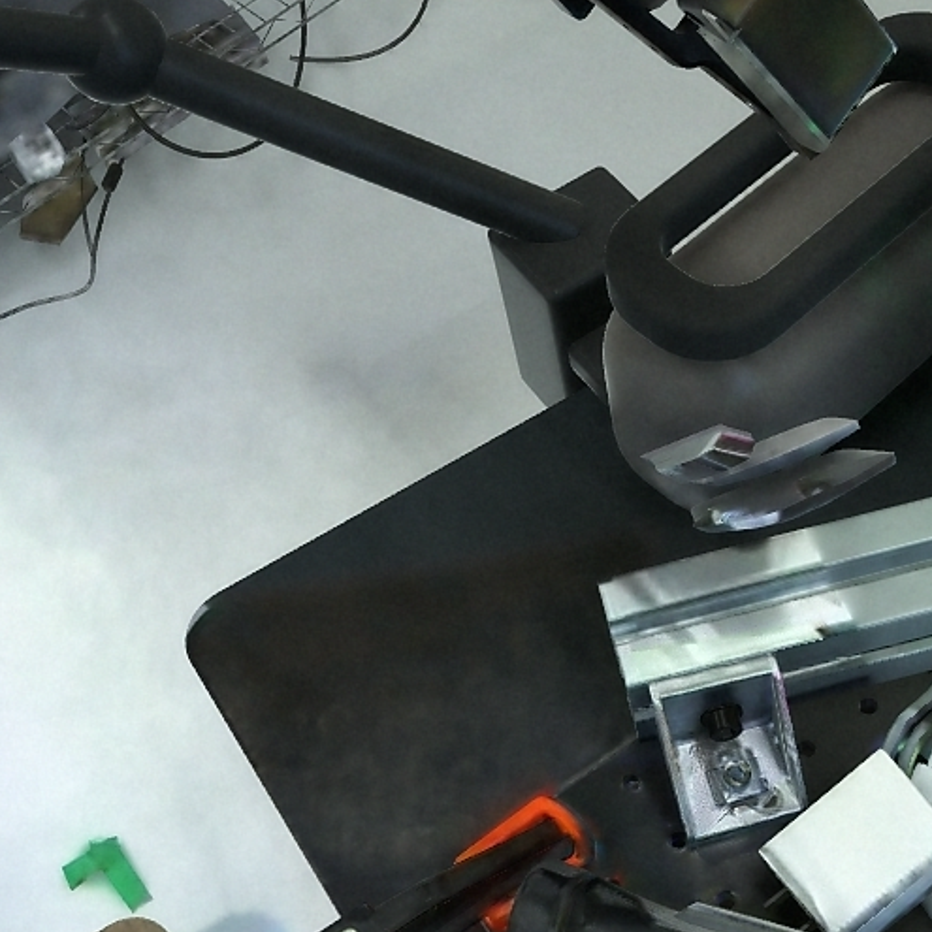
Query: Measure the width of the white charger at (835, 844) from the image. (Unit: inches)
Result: 1.9 inches
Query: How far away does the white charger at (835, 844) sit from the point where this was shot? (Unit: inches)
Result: 19.3 inches
